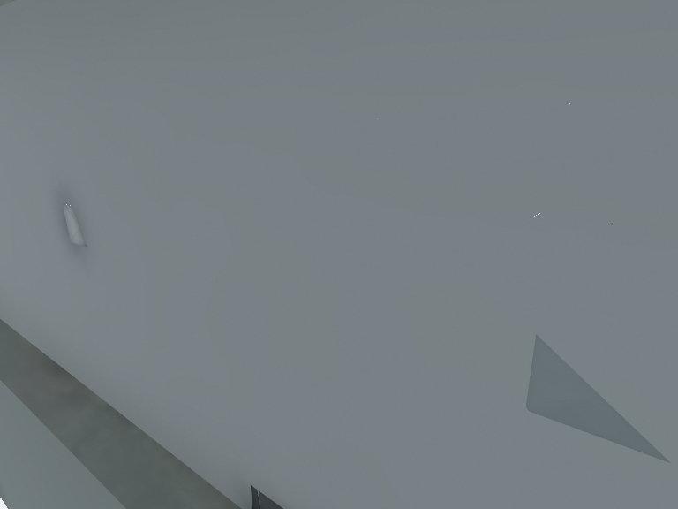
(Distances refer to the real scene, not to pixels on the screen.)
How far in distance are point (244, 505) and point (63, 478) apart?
1.417 ft

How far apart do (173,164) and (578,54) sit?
1.317 feet

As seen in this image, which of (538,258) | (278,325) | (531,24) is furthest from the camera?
(278,325)

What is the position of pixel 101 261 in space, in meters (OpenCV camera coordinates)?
(-0.368, 0.010, 0.673)

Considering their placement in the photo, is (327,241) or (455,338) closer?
(455,338)

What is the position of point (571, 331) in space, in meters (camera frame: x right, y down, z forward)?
(0.144, 0.048, 0.270)

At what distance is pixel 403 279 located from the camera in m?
0.336

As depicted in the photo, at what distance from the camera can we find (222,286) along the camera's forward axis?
48.9 centimetres

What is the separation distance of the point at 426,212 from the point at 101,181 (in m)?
0.491

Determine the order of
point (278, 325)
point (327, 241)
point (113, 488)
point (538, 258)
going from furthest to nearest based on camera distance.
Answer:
point (113, 488)
point (278, 325)
point (327, 241)
point (538, 258)

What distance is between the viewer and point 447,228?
0.302 m

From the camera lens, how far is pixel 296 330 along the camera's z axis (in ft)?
1.415

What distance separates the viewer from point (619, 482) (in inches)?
10.90

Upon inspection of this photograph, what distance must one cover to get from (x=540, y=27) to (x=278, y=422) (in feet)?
1.460

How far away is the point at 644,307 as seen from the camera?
24.2 centimetres

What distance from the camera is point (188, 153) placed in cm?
46.0

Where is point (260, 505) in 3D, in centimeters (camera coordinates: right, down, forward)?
(-10.3, 33.1, 57.2)

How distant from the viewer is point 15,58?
26.09 inches

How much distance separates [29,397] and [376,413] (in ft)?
2.629

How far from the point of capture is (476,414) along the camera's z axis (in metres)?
0.329

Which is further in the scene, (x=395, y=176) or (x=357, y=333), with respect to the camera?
(x=357, y=333)

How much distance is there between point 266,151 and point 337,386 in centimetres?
22.9

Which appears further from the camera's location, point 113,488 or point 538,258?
point 113,488
